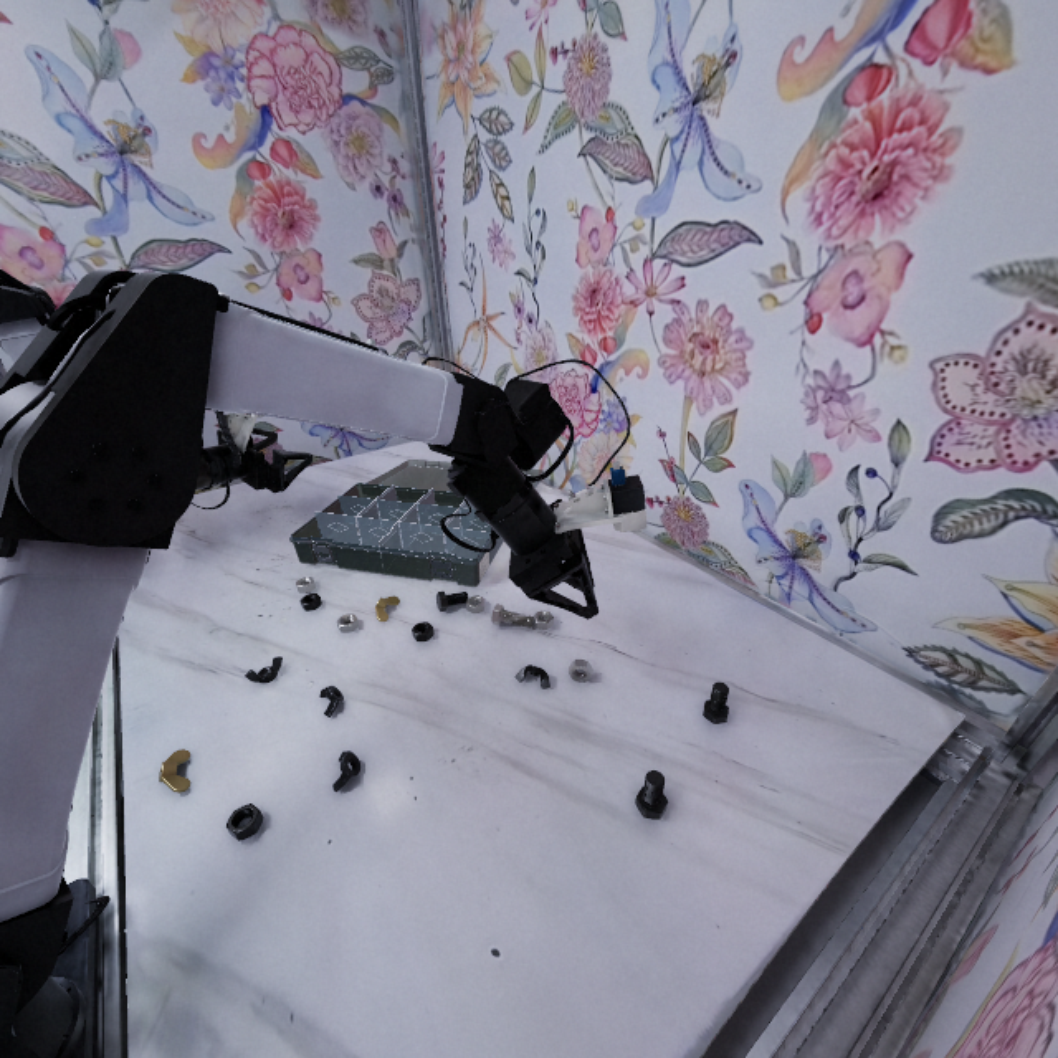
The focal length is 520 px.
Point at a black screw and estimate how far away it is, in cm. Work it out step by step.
Pixel: (652, 800)
Opposite edges: (651, 770), (651, 819)
Size in the image = 819 - 770 = 49 px
True size: about 4.3 cm
Depth = focal length * true size / size in the image = 520 * 4.3 / 49 = 45.6 cm
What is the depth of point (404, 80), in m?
0.998
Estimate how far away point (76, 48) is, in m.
0.757
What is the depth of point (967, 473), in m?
0.503
